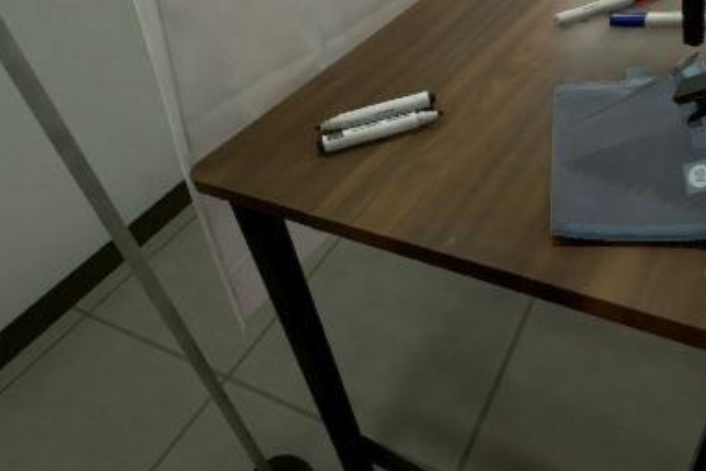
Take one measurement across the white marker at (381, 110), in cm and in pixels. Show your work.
Physical size ≈ 13.6 cm
Opposite edges: (315, 128), (435, 96)
Size in the image = √((435 − 315)² + (128 − 96)²) = 124 px
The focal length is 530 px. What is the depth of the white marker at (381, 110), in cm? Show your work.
Depth = focal length × physical size ÷ size in the image = 530 × 13.6 ÷ 124 = 58.1 cm
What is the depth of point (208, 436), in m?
1.211
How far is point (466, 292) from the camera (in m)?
1.370
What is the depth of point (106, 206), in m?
0.614
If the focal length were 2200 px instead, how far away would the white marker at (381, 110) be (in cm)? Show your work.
Depth = focal length × physical size ÷ size in the image = 2200 × 13.6 ÷ 124 = 241.3 cm
